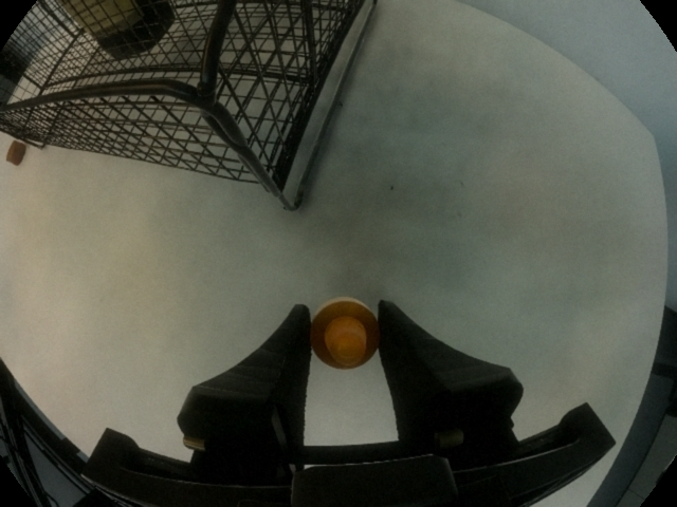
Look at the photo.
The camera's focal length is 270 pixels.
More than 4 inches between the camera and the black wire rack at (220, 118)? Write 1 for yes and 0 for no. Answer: 0
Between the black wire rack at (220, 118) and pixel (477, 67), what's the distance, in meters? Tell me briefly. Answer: The estimated distance from pixel (477, 67) to the black wire rack at (220, 118) is 0.231 meters.
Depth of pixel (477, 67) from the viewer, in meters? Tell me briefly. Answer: From the viewpoint of this photo, pixel (477, 67) is 0.174 meters away.
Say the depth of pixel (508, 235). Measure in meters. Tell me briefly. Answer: The distance from the camera to pixel (508, 235) is 0.162 meters.
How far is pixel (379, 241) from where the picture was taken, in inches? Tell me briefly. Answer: From the lens, pixel (379, 241) is about 6.3 inches away.
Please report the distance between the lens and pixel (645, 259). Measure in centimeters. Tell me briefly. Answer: The camera is separated from pixel (645, 259) by 16.1 centimeters.
